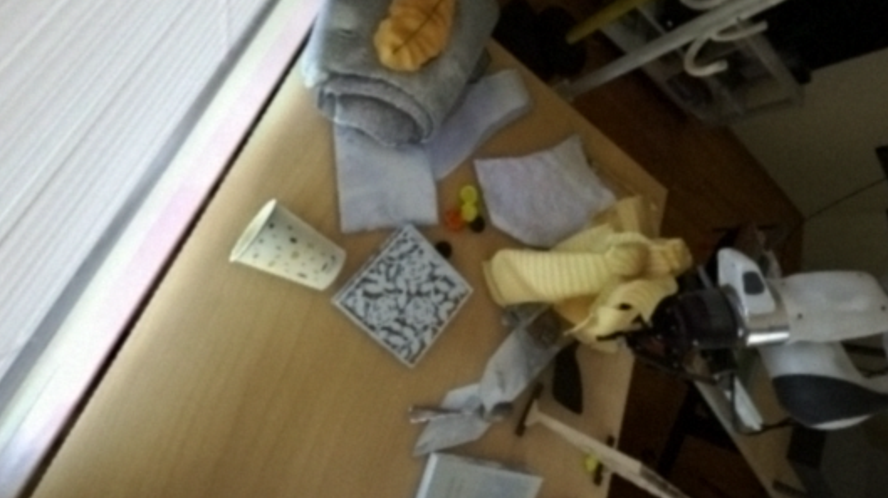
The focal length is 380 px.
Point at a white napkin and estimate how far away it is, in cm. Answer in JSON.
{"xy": [405, 186], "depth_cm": 60.9}
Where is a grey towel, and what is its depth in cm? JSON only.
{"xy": [410, 104], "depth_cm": 55.3}
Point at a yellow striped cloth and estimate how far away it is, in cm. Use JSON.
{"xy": [632, 249], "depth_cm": 54.7}
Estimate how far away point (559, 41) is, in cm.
185.8
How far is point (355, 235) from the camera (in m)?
0.565
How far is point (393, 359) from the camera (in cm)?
58.2
